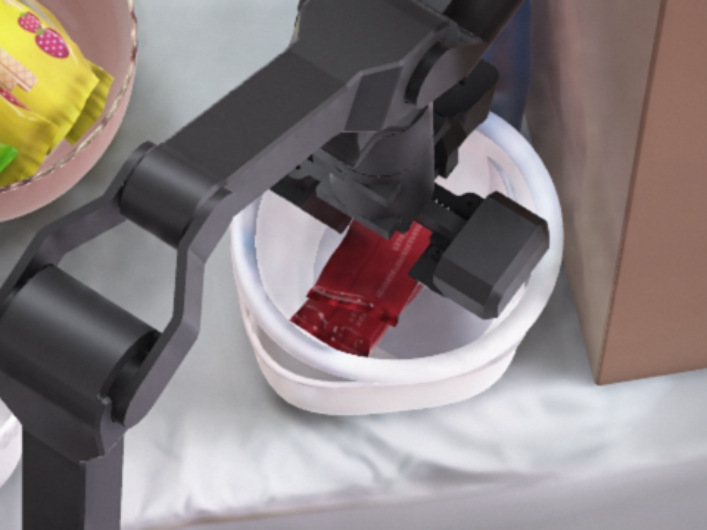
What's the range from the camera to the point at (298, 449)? 2.02 m
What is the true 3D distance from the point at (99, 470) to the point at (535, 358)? 0.42 m
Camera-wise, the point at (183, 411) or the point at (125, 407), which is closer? the point at (125, 407)
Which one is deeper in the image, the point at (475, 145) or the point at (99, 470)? the point at (475, 145)
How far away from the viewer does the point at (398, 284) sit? 1.98 m
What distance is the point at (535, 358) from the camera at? 2.05 m
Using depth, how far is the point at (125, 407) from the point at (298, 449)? 0.42 m
